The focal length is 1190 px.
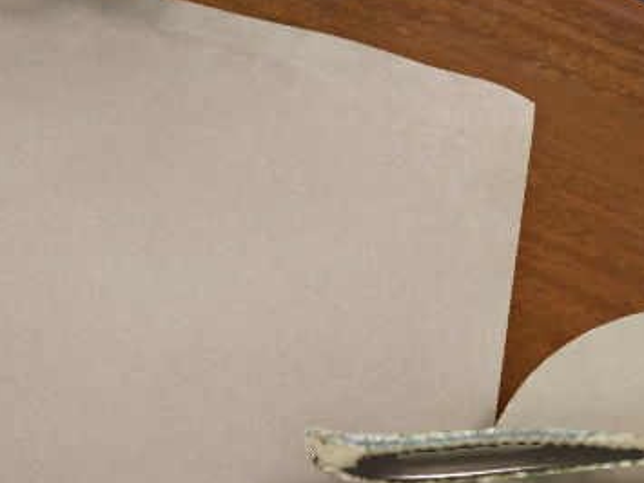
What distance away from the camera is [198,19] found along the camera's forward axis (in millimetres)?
505

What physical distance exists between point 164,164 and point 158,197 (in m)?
0.02

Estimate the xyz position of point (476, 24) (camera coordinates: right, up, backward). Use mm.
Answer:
(72, 102, -555)

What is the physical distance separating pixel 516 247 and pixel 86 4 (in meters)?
0.21

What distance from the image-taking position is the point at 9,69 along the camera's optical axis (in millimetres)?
455

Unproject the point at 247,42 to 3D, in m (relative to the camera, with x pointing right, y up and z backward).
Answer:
(-0.031, 0.083, -0.500)

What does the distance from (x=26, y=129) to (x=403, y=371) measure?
163mm

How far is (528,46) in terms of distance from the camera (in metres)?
0.55

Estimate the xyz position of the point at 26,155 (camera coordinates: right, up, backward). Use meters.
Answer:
(-0.102, 0.030, -0.418)

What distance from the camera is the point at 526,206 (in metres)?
0.45

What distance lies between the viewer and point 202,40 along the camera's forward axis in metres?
0.49

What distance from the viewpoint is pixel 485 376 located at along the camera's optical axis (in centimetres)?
37.2

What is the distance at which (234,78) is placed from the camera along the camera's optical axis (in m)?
0.48

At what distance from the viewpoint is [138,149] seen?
16.99 inches

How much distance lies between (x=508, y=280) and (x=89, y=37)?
7.78 inches

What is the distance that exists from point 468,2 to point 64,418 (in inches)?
12.63

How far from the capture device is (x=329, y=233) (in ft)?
1.36

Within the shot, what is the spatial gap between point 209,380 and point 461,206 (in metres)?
0.13
